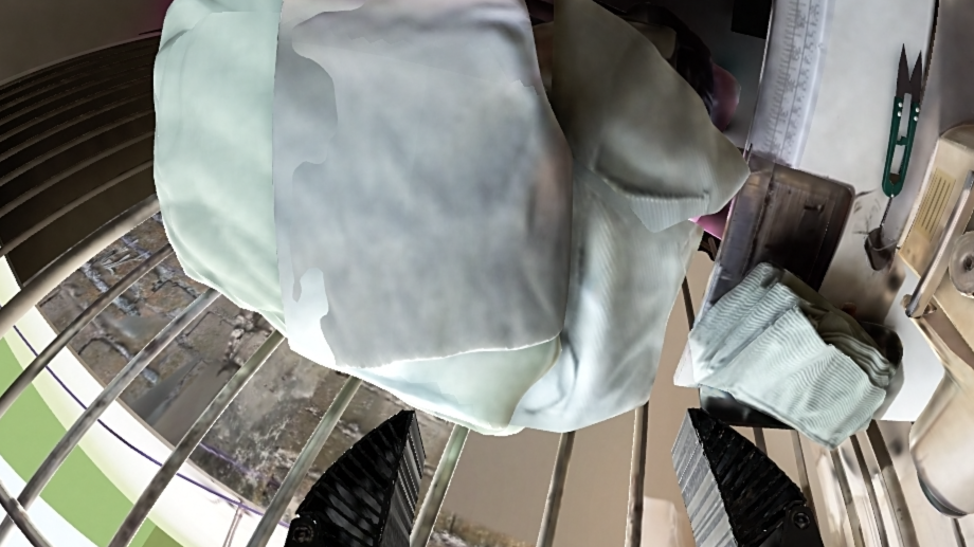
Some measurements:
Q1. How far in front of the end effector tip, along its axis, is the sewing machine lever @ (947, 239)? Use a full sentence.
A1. Ignoring sideways offset, the sewing machine lever @ (947, 239) is ahead of the fingertips along the tool axis by 9 cm.

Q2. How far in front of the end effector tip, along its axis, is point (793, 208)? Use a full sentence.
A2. Ignoring sideways offset, point (793, 208) is ahead of the fingertips along the tool axis by 21 cm.

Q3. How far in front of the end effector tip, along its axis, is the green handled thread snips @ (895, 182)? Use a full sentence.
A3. Ignoring sideways offset, the green handled thread snips @ (895, 182) is ahead of the fingertips along the tool axis by 16 cm.

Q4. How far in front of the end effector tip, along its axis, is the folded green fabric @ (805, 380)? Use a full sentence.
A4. Ignoring sideways offset, the folded green fabric @ (805, 380) is ahead of the fingertips along the tool axis by 11 cm.

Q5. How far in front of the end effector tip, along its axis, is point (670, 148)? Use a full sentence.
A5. Ignoring sideways offset, point (670, 148) is ahead of the fingertips along the tool axis by 11 cm.

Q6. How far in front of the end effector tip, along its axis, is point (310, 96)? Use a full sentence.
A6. Ignoring sideways offset, point (310, 96) is ahead of the fingertips along the tool axis by 11 cm.

